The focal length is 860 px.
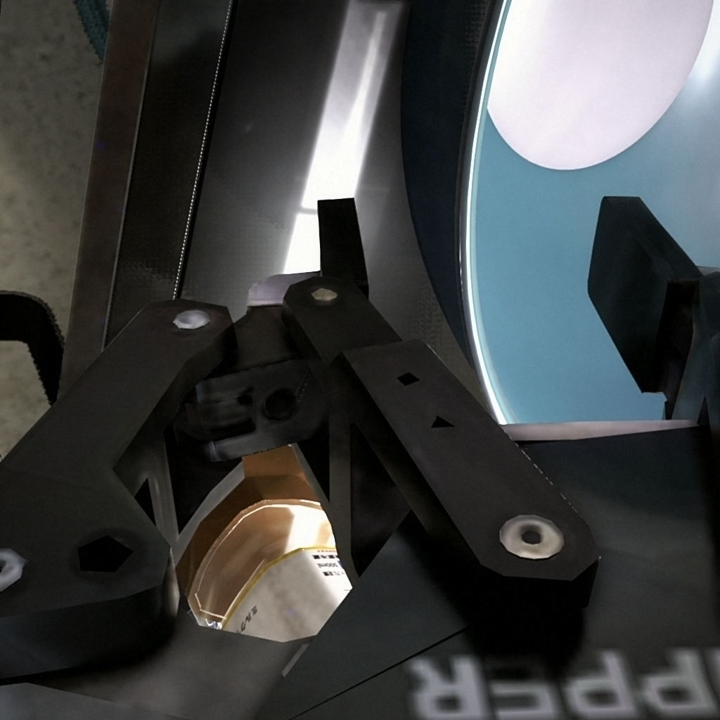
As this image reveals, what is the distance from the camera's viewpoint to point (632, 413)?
1.099 ft

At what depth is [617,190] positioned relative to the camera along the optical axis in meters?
0.376

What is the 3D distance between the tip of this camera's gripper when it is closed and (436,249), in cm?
5.0

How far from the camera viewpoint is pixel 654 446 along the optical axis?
99mm

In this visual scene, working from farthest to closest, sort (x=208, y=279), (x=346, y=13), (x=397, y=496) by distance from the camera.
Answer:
(x=208, y=279) → (x=346, y=13) → (x=397, y=496)

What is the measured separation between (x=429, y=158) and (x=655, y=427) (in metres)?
0.122

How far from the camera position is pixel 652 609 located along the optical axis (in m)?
0.078

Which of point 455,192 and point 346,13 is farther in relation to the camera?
point 346,13

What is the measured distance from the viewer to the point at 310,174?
1.026 ft

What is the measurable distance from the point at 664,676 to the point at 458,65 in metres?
0.148

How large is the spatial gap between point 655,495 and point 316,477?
1.94 inches

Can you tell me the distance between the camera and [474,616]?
7.7 centimetres

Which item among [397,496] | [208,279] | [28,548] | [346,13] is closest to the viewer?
[28,548]

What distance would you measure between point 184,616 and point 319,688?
0.018 m

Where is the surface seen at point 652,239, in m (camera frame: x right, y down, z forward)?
(0.050, -0.021, 0.147)

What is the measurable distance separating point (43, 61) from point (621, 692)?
1.171ft

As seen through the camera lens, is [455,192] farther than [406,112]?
No

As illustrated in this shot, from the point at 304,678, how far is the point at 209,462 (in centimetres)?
5.7

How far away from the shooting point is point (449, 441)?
87 mm

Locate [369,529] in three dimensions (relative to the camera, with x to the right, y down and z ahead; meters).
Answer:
(0.001, 0.022, 0.111)

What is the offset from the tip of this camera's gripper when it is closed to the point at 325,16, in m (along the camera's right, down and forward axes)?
(-0.034, -0.091, 0.116)

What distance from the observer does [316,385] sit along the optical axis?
0.124m

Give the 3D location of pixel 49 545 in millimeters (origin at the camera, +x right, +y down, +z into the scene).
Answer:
(-29, 17, 81)

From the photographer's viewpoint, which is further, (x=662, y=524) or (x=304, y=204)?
(x=304, y=204)

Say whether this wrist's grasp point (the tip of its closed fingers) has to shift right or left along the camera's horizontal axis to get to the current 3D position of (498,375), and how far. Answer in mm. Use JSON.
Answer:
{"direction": "right", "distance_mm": 24}

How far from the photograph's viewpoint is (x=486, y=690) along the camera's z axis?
0.234 ft

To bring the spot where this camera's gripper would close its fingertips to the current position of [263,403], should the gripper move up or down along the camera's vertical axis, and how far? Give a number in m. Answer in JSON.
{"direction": "down", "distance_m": 0.030}
